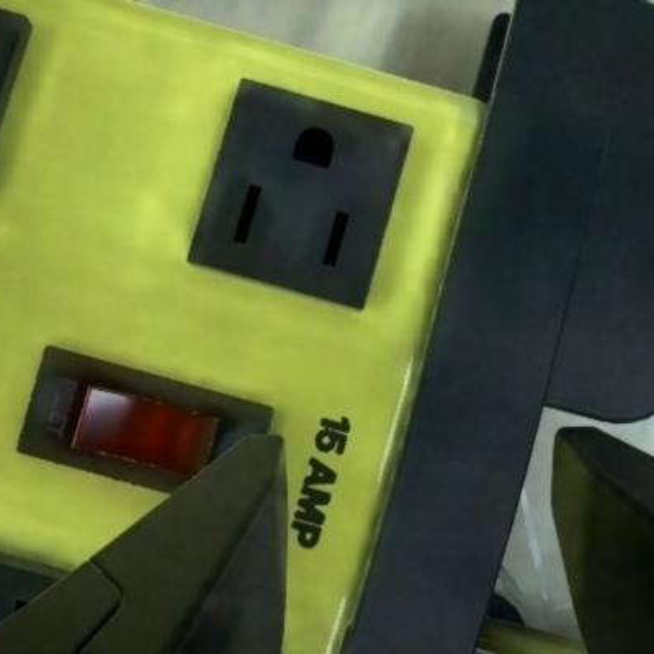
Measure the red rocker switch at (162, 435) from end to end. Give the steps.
Real span ≈ 1.8 cm
Endpoints: (80, 415), (210, 448)
Span in pixels = √((210 − 80)² + (448 − 415)²) = 134 px
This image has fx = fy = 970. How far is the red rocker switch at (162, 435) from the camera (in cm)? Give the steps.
Depth = focal length × real span ÷ span in pixels = 970 × 1.8 ÷ 134 = 13.0 cm
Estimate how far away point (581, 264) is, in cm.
13.6
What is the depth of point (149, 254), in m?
0.136
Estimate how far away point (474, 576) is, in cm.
13.2
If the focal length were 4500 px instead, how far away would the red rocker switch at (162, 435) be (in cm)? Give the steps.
Depth = focal length × real span ÷ span in pixels = 4500 × 1.8 ÷ 134 = 60.4 cm
